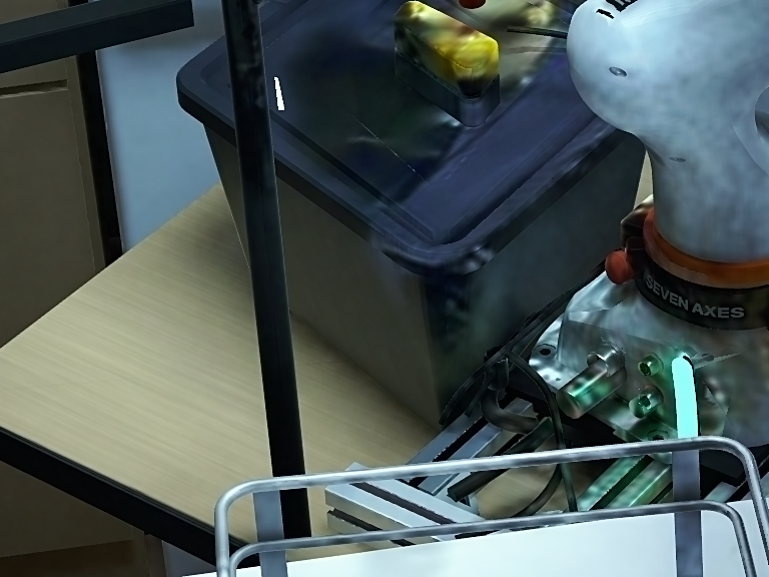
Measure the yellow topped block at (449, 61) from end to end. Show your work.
True size ≈ 10.2 cm
Endpoints: (393, 22), (500, 97)
Size in the image = sqrt((500 - 393)^2 + (97 - 22)^2) = 131 px
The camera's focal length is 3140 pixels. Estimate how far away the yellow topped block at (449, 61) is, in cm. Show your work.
Depth = focal length * true size / size in the image = 3140 * 10.2 / 131 = 244.5 cm
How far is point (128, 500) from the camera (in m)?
2.39
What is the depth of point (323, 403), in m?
2.45
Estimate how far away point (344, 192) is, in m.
2.33
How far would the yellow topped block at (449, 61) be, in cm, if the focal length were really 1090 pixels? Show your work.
Depth = focal length * true size / size in the image = 1090 * 10.2 / 131 = 84.9 cm
